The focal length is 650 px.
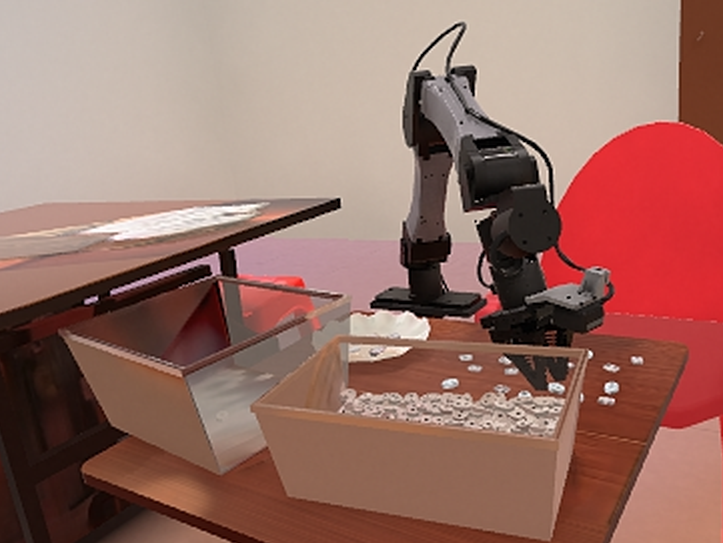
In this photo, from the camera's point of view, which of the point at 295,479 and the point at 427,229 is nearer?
the point at 295,479

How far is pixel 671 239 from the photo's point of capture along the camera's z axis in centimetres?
140.5

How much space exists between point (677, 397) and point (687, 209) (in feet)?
1.676

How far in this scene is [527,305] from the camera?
2.409ft

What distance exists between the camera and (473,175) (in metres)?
0.741

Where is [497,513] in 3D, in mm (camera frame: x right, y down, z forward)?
(119, 212, 565)

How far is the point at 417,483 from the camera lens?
587 millimetres

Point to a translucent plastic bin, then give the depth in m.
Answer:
[525, 483], 0.537 m

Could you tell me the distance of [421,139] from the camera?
3.178 ft

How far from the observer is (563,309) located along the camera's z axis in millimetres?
685

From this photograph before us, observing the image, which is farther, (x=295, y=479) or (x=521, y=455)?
(x=295, y=479)

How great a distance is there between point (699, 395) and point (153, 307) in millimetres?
856

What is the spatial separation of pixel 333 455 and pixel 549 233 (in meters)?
0.311

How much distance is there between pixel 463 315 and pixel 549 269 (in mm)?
443

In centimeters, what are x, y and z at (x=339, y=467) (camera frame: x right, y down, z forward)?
(-2.1, 18.8, 61.8)

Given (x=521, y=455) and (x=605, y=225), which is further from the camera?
(x=605, y=225)

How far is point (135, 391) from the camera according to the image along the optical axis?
30.34 inches

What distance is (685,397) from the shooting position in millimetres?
1029
